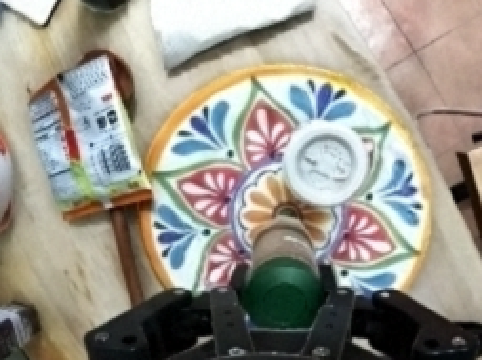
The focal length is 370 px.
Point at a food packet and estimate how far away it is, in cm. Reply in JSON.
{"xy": [73, 132], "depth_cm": 29.6}
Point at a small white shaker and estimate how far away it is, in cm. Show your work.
Location: (330, 170)
Edges: (283, 152), (367, 177)
Apparent span = √((367 - 283)² + (177 - 152)²) = 88 px
Actual span ≈ 5.0 cm
Distance from the camera = focal length × actual span / apparent span = 370 × 5.0 / 88 = 21.0 cm
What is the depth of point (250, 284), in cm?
17.1
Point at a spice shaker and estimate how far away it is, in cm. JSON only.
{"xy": [294, 239], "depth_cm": 22.3}
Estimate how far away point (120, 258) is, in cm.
31.4
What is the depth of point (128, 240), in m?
0.32
